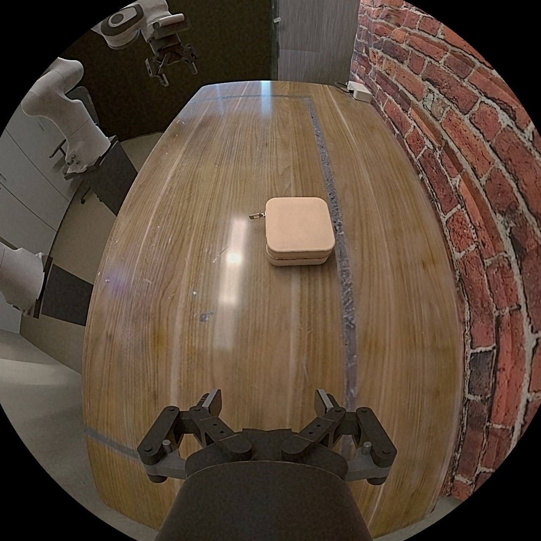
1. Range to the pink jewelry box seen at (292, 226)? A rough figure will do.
Close to 29 centimeters.
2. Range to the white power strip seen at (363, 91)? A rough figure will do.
Close to 54 centimeters.
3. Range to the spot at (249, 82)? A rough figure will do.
Close to 64 centimeters.
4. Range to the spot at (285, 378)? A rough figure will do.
Close to 26 centimeters.
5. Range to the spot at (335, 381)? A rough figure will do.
Close to 26 centimeters.
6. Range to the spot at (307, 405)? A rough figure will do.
Close to 25 centimeters.
